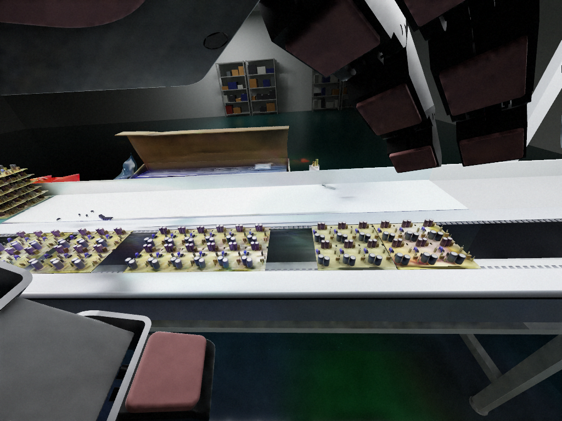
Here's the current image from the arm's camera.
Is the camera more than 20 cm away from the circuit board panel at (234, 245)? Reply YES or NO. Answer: YES.
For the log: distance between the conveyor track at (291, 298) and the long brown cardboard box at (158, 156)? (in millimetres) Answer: About 802 mm, straight-line.
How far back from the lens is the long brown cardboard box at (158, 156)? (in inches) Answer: 32.7 in.
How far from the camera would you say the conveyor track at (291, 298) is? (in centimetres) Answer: I'd estimate 35.4 cm.
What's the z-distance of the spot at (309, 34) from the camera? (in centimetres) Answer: The depth is 6.6 cm.
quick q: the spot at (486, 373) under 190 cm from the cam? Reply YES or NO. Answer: YES.
